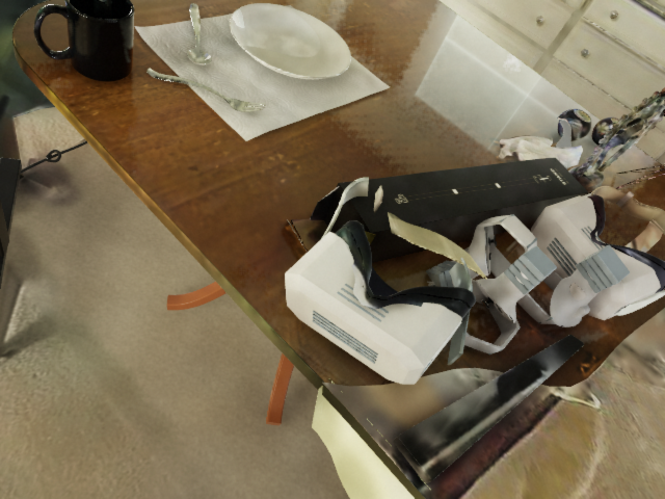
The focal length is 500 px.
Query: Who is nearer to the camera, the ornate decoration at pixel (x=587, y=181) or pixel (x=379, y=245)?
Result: Pixel (x=379, y=245).
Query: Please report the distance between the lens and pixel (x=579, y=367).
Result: About 66.7 cm.
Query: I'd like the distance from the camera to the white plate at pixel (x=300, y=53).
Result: About 90.5 cm.
